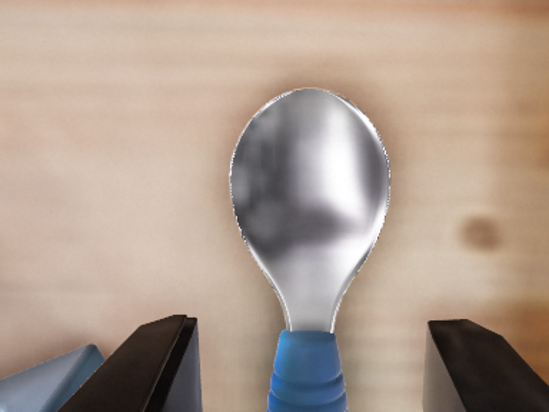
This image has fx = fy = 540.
[request] Compute the depth of the surface at (39, 401) in camera coordinates.
[reply] The surface at (39, 401) sits about 113 millimetres away.
[request] Could you check if the spoon seen at (285, 193) is closer to the camera than 40 millimetres? Answer yes or no.
[reply] no
[request] In this picture, how far from the camera is the surface at (157, 342)?
[reply] Approximately 95 millimetres.
[request] Estimate depth: the surface at (385, 159).
[reply] Around 102 millimetres.
[request] What's the distance to the surface at (333, 179) from the camera position?
[reply] 107 millimetres or so.
[request] How far away from the viewer does the surface at (379, 206) sit?
[reply] 106 millimetres from the camera.
[request] Depth reading at the surface at (262, 223)?
[reply] 110 millimetres from the camera.
